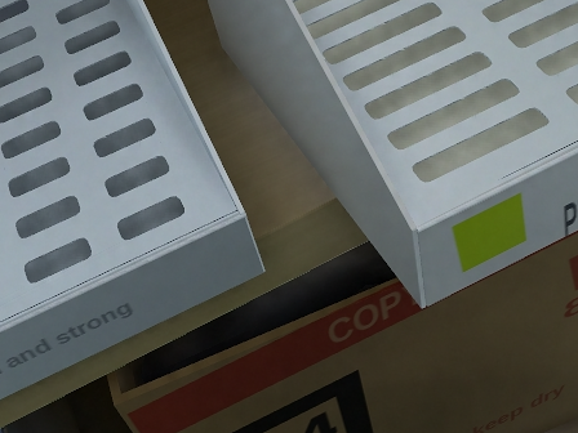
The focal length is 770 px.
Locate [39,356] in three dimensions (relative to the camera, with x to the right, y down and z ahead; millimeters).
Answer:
(-65, 36, 196)

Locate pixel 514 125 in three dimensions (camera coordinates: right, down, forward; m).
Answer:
(0.059, -0.024, 0.211)

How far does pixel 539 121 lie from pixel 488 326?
0.18 m

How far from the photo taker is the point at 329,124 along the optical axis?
7.71 inches

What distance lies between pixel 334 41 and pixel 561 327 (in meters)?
0.25

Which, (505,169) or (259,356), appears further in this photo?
(259,356)

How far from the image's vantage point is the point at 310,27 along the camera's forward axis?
0.24 m

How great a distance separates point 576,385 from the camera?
446 mm

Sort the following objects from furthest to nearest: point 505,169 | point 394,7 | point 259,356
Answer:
1. point 259,356
2. point 394,7
3. point 505,169

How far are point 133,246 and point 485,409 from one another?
29.0 cm

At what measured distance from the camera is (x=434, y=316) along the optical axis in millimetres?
349

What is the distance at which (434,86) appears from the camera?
0.22 metres

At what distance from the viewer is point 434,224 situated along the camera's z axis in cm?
17.4

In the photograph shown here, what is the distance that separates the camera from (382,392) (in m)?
0.38

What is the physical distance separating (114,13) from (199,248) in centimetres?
9.1

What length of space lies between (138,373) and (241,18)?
171mm

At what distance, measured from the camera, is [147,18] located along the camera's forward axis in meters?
0.20

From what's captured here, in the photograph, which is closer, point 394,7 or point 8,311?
point 8,311

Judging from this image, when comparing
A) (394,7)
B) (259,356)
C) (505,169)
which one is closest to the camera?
(505,169)

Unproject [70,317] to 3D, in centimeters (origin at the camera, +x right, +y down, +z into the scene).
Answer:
(-5.5, 2.6, 19.2)

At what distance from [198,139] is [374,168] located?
56 mm

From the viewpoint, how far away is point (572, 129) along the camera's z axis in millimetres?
184
